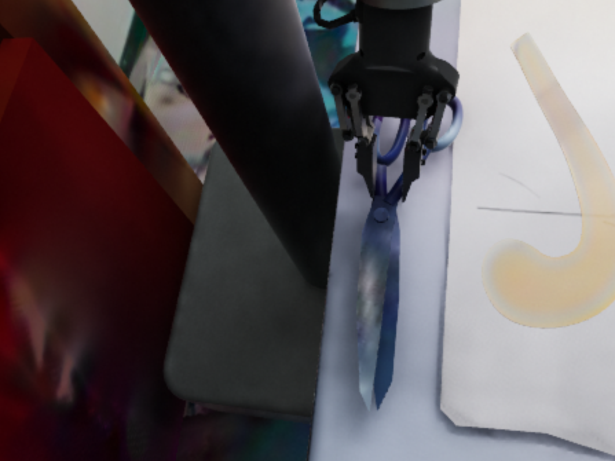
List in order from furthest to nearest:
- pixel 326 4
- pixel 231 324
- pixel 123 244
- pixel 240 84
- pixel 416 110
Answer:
pixel 326 4 → pixel 231 324 → pixel 123 244 → pixel 240 84 → pixel 416 110

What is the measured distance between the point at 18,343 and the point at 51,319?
6.9 centimetres

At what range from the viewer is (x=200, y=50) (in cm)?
45.5

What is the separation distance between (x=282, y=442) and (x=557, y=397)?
34.09 inches

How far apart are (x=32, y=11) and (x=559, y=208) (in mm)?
698

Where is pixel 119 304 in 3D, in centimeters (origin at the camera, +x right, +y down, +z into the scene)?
(-32.2, 12.6, 96.6)

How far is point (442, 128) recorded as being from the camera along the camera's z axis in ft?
1.811

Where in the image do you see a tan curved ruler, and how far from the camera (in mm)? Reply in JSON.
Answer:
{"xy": [608, 240], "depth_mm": 479}

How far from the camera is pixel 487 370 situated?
459 millimetres

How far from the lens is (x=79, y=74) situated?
34.00 inches

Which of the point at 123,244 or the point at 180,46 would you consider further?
the point at 123,244

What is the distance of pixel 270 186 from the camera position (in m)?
0.672

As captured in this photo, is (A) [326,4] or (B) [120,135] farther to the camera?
(A) [326,4]

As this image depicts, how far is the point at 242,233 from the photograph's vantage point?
3.659 ft

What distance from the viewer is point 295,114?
0.570 m

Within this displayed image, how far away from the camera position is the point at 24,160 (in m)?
0.717

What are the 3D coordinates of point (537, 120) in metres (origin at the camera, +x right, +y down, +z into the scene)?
(0.209, -0.101, 0.535)

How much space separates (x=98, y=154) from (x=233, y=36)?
0.513m
